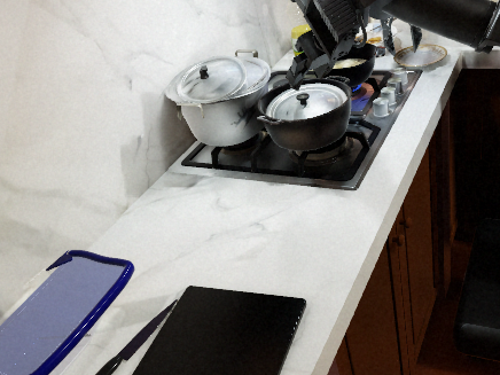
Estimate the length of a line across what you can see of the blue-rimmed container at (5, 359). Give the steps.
Physical size ≈ 13.7 cm
Edges: (27, 298), (84, 350)
Size in the image = √((84 − 27)² + (350 − 298)²) = 77 px
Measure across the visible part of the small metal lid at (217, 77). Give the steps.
Physical size ≈ 16.2 cm
Edges: (177, 91), (245, 68)
Size in the image = √((245 − 177)² + (91 − 68)²) = 72 px
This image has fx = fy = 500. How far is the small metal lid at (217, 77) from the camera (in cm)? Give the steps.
Distance = focal length × physical size ÷ size in the image = 500 × 16.2 ÷ 72 = 112.5 cm
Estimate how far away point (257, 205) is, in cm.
108.0
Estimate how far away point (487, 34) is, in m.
0.773
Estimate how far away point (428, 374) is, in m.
1.704
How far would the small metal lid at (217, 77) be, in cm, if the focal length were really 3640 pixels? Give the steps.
Distance = focal length × physical size ÷ size in the image = 3640 × 16.2 ÷ 72 = 819.0 cm
